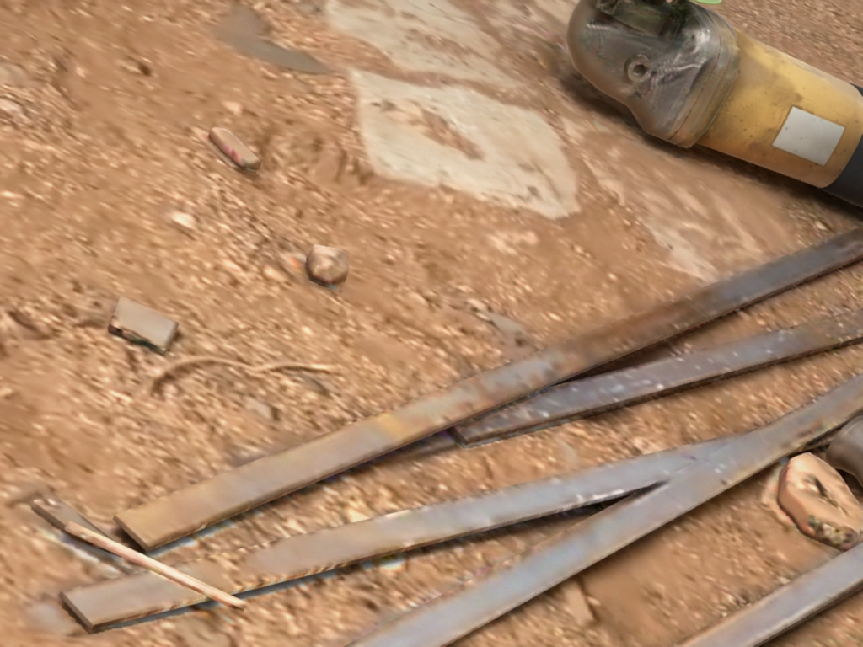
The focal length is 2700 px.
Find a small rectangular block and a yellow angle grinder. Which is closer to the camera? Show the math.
Small rectangular block: at (151, 331), depth ≈ 113.8 cm
Yellow angle grinder: at (803, 111), depth ≈ 154.7 cm
Depths: 113.8 < 154.7
Closer: small rectangular block
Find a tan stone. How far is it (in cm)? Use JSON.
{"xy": [816, 505], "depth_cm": 126.3}
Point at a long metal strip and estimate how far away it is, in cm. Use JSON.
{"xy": [205, 497], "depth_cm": 103.8}
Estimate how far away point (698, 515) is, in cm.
122.9
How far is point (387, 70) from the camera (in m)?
1.463
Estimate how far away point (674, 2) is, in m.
1.561
